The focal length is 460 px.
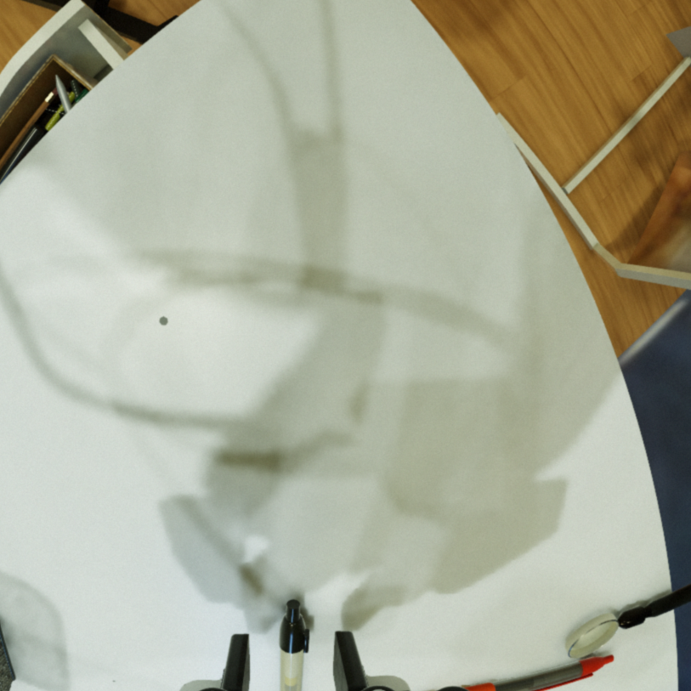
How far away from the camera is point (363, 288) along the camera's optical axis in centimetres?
12.0

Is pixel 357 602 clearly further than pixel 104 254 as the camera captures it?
Yes

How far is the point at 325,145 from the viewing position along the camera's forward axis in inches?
4.22

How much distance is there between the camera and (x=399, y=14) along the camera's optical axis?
0.10m

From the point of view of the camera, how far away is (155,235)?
10.8 centimetres

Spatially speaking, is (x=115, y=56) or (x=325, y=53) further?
(x=115, y=56)

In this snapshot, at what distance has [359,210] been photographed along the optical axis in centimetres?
11.3

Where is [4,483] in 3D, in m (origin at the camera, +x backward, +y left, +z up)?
(-0.125, 0.117, -0.050)

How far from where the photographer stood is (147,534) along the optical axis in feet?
0.45

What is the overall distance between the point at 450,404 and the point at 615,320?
3.356 feet

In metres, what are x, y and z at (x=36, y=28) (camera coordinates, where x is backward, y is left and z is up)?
(-0.603, 0.584, 0.630)

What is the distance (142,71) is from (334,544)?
15.3 cm

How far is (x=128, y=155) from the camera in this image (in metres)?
0.10

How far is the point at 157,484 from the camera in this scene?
131 millimetres

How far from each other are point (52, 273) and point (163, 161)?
1.74 inches

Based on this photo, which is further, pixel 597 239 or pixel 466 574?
pixel 597 239

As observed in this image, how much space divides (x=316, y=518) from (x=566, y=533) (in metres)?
0.10
